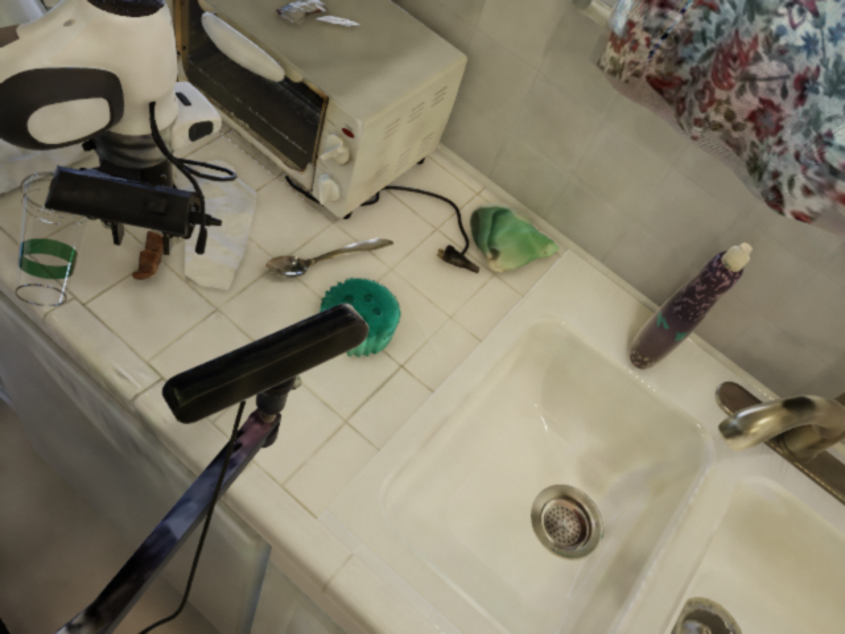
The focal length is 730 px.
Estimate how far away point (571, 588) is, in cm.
104.2
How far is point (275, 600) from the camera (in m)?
1.10
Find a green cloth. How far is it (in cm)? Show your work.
Position in the image: (519, 245)
Edges: (475, 208), (529, 262)
Size in the image = sqrt((529 - 475)**2 + (262 - 208)**2) = 76 px
Physical size ~ 12.2 cm
Distance = focal length * physical size / size in the image = 730 * 12.2 / 76 = 117.2 cm
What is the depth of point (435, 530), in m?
1.03
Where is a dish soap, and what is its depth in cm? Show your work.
Position in the image: (663, 329)
Edges: (677, 290), (704, 318)
Size in the image = sqrt((704 - 677)**2 + (318 - 290)**2) = 39 px
Physical size ~ 5.0 cm
Distance = focal length * physical size / size in the image = 730 * 5.0 / 39 = 93.6 cm
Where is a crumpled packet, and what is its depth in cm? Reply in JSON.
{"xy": [293, 12], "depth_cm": 96.3}
